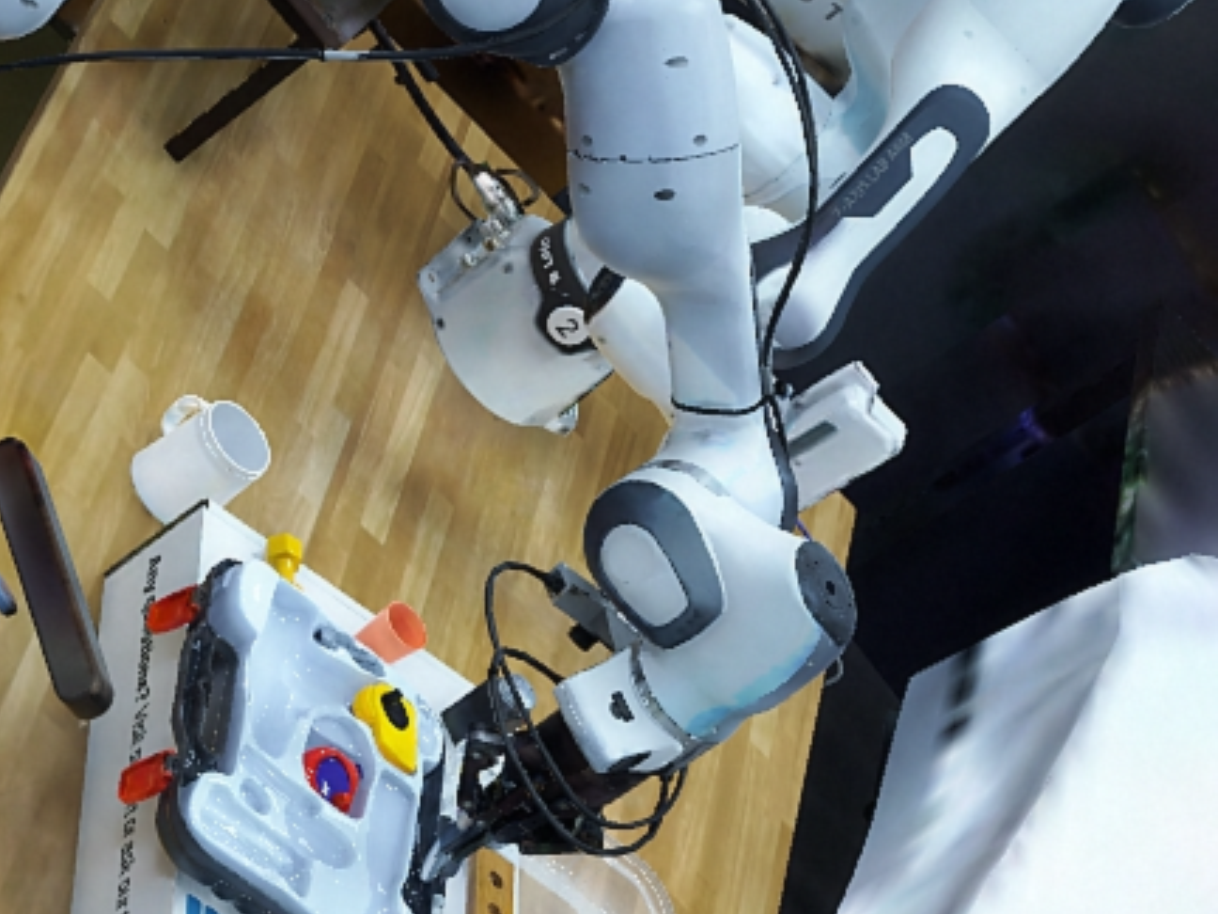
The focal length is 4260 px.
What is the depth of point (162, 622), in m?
2.959
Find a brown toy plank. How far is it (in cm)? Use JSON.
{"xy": [494, 884], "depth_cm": 308.0}
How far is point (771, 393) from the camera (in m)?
2.822
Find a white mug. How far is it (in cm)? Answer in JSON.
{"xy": [170, 486], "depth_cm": 320.9}
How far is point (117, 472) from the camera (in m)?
3.222
